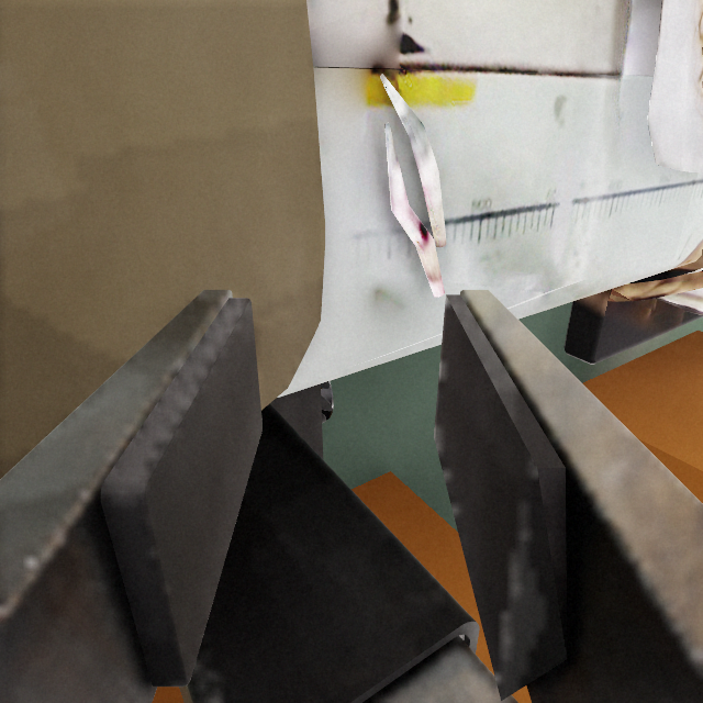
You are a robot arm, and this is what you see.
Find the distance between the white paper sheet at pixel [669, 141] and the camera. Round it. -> roughly 0.25 metres
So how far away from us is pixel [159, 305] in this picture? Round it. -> roughly 0.15 metres
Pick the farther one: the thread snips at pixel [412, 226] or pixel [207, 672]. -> pixel [207, 672]
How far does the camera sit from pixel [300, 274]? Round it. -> roughly 0.18 metres
